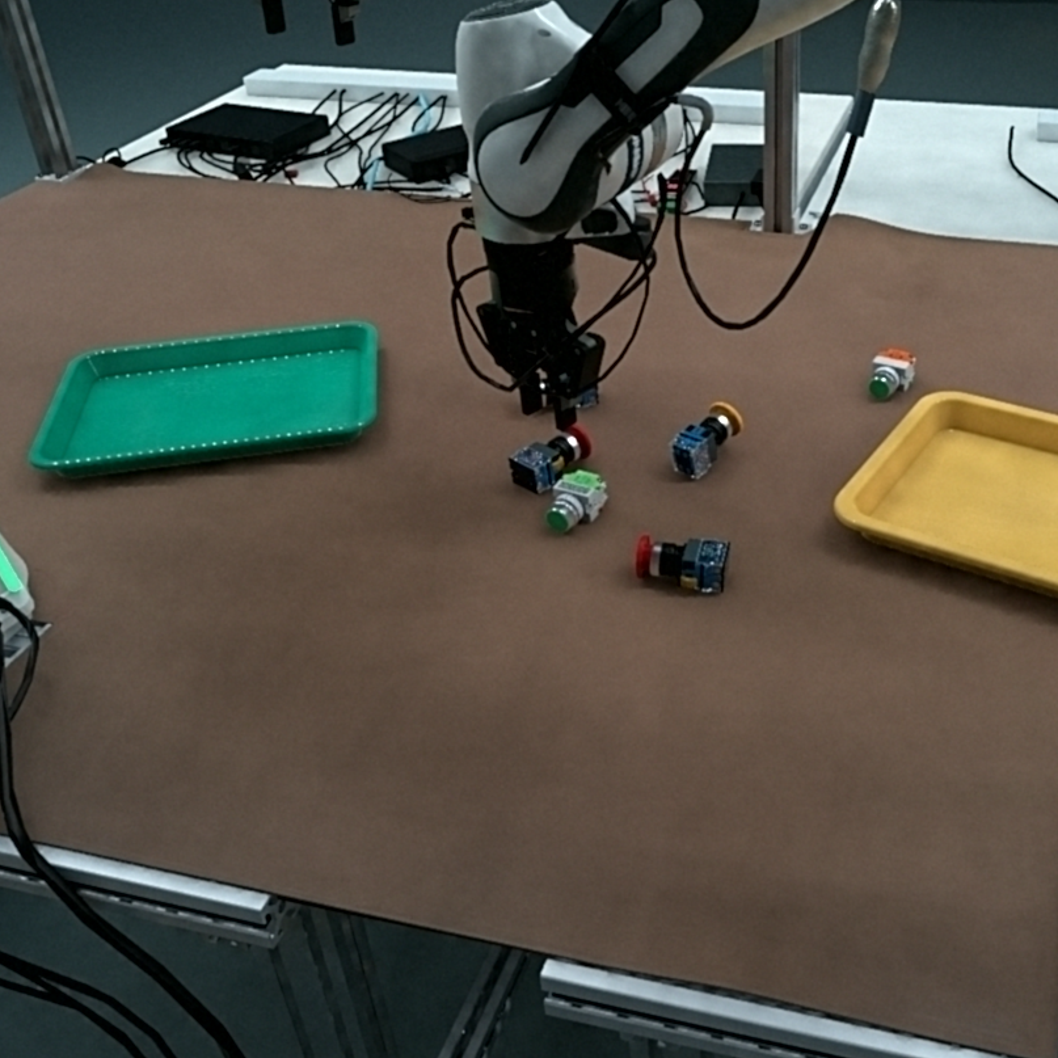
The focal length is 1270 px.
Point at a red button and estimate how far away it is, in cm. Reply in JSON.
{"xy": [696, 556], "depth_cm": 107.4}
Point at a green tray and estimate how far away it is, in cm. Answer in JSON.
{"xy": [214, 388], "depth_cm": 139.5}
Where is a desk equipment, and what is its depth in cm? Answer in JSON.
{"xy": [277, 140], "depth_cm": 203.9}
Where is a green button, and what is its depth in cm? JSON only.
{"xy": [585, 493], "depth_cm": 115.8}
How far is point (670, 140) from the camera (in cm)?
95.5
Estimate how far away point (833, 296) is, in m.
1.57
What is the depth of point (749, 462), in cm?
125.3
